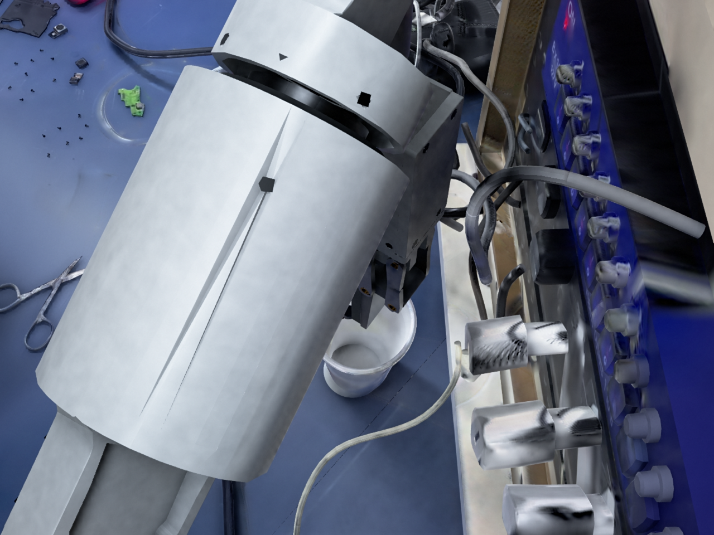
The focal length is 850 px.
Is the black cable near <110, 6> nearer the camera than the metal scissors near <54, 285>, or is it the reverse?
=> metal scissors
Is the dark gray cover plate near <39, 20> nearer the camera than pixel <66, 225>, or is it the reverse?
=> pixel <66, 225>
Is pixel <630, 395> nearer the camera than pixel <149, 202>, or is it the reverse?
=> pixel <149, 202>
